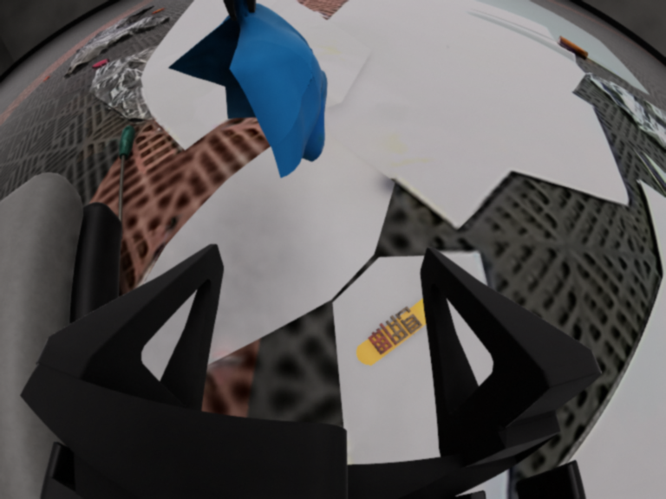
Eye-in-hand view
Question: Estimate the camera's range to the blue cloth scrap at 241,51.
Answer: 13.6 cm.

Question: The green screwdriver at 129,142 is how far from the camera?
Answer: 45.9 cm.

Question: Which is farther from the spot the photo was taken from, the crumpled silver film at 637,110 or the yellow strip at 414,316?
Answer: The crumpled silver film.

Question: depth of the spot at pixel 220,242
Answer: 35.8 cm.

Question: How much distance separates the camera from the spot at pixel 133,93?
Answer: 59.2 cm.

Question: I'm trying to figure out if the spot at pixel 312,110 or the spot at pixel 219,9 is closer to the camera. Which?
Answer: The spot at pixel 312,110.

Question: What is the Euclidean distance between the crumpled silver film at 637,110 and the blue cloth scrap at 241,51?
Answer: 122.0 cm.

